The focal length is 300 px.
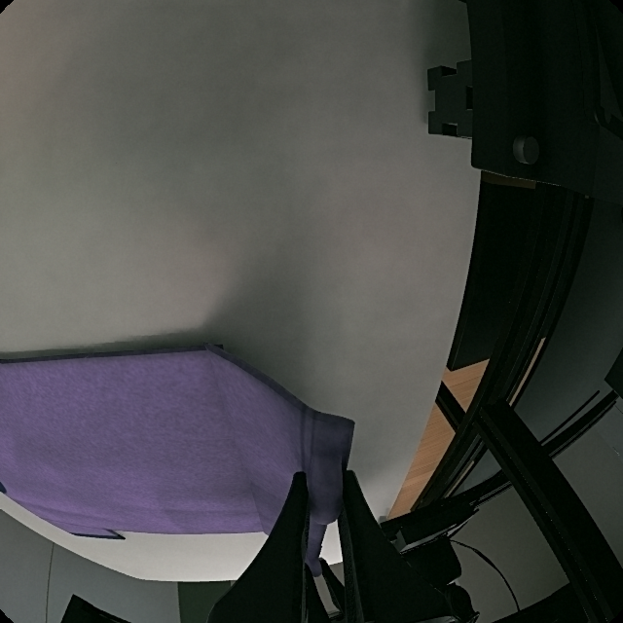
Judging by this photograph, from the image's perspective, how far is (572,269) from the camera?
0.557ft

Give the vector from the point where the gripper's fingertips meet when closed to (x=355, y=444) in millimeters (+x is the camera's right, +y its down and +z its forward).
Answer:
(30, 33, 109)

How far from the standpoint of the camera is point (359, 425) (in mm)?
206

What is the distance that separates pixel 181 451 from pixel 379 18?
259 mm

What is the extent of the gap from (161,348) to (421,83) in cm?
17.3

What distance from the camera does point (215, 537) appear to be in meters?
0.296

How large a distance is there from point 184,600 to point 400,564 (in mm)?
1110

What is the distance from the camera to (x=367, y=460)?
242 millimetres

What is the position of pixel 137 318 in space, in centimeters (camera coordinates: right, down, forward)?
(-8.1, 0.3, 12.3)

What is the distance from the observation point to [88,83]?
0.215 feet

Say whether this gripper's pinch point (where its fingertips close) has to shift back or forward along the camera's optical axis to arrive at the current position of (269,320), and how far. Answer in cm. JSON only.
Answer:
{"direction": "forward", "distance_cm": 2.9}

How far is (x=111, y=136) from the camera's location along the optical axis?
0.081 meters

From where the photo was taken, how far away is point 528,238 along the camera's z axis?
18.1 centimetres

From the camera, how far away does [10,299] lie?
3.81 inches

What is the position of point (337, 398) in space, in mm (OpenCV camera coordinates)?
(16, 55, 182)

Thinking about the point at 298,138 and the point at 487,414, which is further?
the point at 487,414

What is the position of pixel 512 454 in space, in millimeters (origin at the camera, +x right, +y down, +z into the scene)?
(171, 121, 192)

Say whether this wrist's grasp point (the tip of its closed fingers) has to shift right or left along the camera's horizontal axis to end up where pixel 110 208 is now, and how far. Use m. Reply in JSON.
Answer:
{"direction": "left", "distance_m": 0.086}

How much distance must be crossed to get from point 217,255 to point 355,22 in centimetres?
11.4

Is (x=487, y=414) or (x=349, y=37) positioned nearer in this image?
(x=349, y=37)

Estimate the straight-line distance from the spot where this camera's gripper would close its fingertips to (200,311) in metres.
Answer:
0.094

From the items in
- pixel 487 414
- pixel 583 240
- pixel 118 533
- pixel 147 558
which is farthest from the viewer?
pixel 147 558

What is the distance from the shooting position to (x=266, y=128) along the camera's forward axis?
0.095 meters

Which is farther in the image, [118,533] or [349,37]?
[118,533]

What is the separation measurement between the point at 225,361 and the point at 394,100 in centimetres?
13.3

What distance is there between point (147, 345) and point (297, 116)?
12.3 centimetres

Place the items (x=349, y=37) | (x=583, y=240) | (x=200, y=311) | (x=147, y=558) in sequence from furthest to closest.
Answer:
(x=147, y=558), (x=583, y=240), (x=200, y=311), (x=349, y=37)
